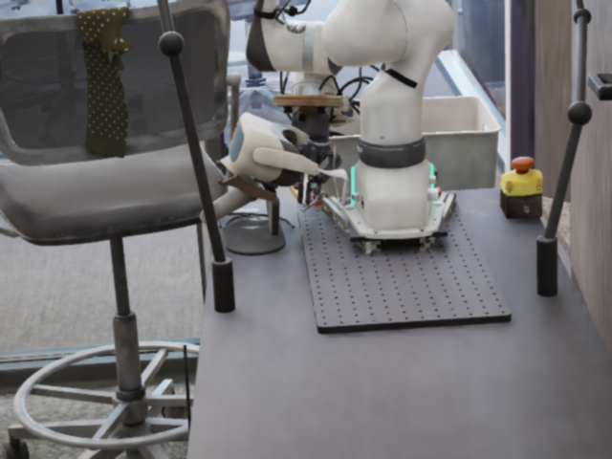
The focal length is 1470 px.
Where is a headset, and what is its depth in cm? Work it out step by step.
Pixel: (251, 142)
Edges: (231, 139), (347, 175)
Apparent size = √((347 - 231)² + (175 - 139)²) = 121 px
Actual size ≈ 22.3 cm
Depth = focal length · actual size / apparent size = 1470 · 22.3 / 121 = 270.9 cm
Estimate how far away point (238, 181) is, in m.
2.59
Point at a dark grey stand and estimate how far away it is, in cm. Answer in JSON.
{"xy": [268, 243], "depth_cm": 264.7}
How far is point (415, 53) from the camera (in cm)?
256.2
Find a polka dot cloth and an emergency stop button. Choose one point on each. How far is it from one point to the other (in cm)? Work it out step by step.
Polka dot cloth: at (104, 126), depth ≈ 275.6 cm
Emergency stop button: at (526, 203), depth ≈ 272.1 cm
Difference in the image plane ≈ 79.9 cm
Depth difference = 275.6 - 272.1 = 3.5 cm
Total distance = √(difference in the image plane² + depth difference²) = √(79.9² + 3.5²) = 80.0 cm
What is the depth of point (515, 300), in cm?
237.1
